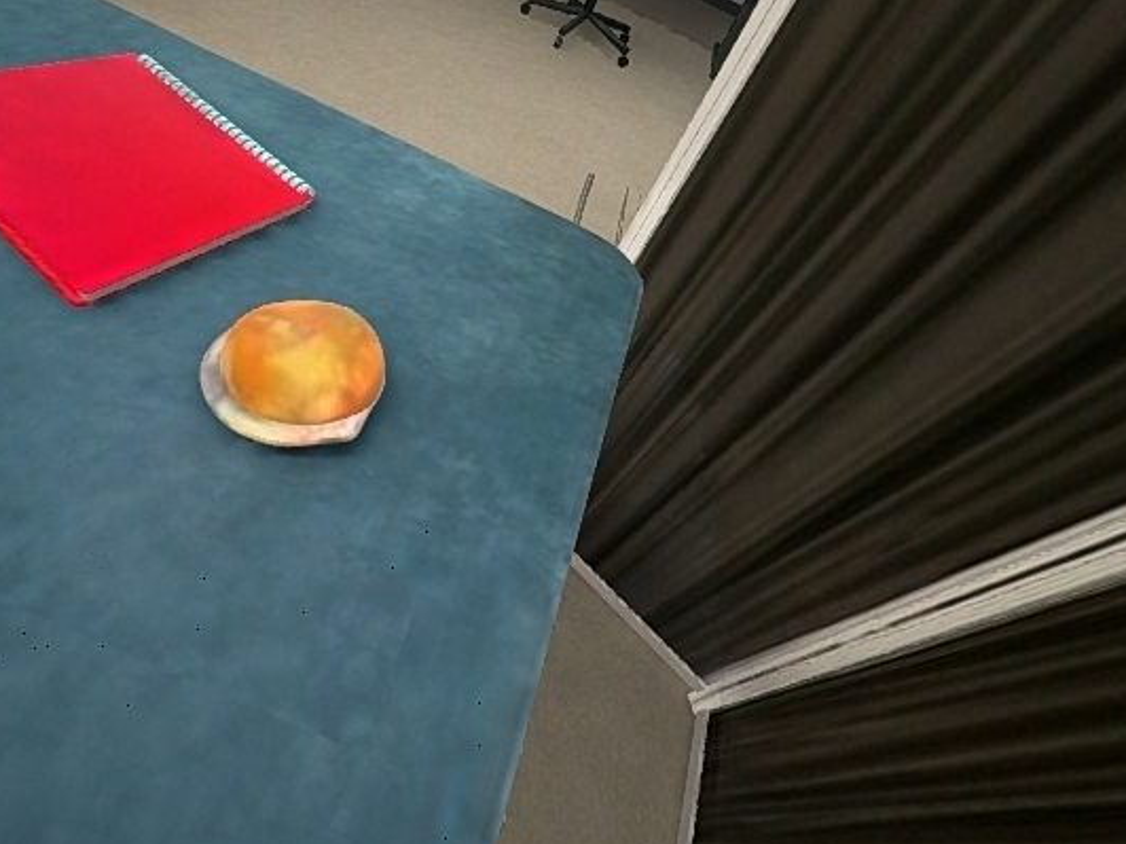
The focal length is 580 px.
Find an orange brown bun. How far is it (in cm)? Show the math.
Location: (312, 388)
Opposite edges: (201, 373), (384, 373)
Apparent size = 384 - 201 = 183 px
Physical size ~ 9.2 cm
Depth = focal length * physical size / apparent size = 580 * 9.2 / 183 = 29.2 cm
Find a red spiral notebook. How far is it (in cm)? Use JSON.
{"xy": [64, 149], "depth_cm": 37.0}
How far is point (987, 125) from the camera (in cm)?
46.9
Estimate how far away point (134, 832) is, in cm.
19.7
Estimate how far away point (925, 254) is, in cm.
53.4
